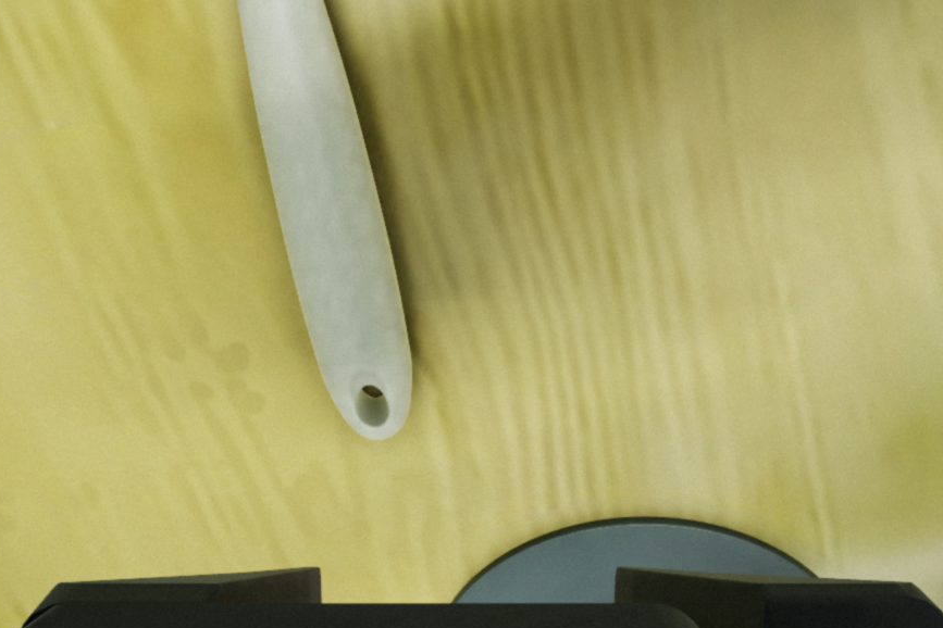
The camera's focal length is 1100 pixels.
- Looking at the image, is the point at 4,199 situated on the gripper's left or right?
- left
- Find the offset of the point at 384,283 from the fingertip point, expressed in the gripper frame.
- left 19 mm, then up 43 mm, then forward 96 mm
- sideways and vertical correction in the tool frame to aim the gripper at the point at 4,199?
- left 123 mm, then up 63 mm
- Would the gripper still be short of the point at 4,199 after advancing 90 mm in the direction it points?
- yes
